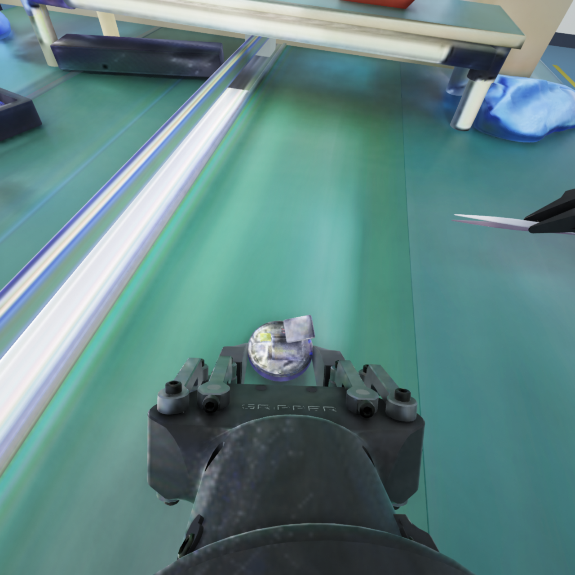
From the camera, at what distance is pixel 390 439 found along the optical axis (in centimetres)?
10.9

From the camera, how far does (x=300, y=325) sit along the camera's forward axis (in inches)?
8.86

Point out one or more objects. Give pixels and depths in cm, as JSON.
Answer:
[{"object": "long black block", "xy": [127, 54], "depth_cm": 53.9}, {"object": "silver tweezers", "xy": [518, 226], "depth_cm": 29.1}]

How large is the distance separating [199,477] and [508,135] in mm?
586

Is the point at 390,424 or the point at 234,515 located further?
the point at 390,424

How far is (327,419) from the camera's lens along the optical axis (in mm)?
117

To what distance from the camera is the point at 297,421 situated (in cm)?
8.9

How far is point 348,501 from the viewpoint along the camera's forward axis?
63 mm

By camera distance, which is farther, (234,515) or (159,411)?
(159,411)

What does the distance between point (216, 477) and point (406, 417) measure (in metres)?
0.067

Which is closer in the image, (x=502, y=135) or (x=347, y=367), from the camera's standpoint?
(x=347, y=367)

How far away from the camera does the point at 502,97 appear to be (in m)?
0.476

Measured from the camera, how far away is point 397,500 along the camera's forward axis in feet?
0.361

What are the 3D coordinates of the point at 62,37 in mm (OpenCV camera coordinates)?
(-355, -393, 556)

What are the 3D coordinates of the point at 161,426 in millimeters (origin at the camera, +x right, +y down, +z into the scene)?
(-39, 43, 108)

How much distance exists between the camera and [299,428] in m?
0.085

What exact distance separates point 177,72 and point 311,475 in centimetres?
64.1

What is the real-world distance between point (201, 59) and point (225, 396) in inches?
23.17
